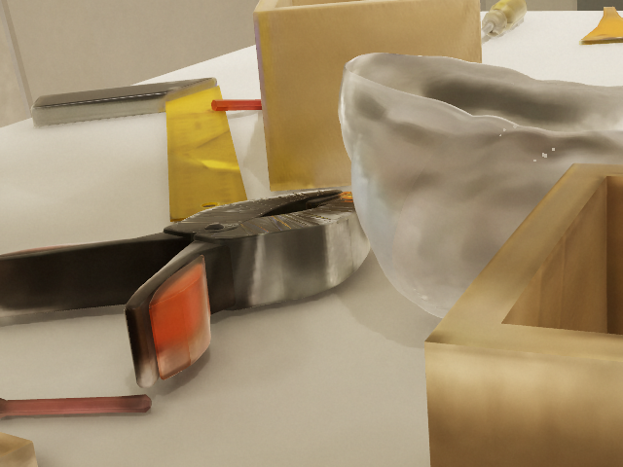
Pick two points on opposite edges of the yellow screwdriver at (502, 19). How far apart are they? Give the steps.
Actual span ~ 2.5 cm
Edge pixels: (495, 3), (508, 30)
Span in pixels = sqrt((508 - 495)**2 + (30 - 3)**2) = 30 px
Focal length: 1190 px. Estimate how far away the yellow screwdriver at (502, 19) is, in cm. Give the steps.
Depth = focal length * actual span / span in pixels = 1190 * 2.5 / 30 = 99.2 cm
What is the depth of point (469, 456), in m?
0.195
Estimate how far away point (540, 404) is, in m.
0.187
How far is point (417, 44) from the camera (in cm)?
58.8
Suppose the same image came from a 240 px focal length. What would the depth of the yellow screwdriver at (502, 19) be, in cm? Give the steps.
Depth = focal length * actual span / span in pixels = 240 * 2.5 / 30 = 20.0 cm
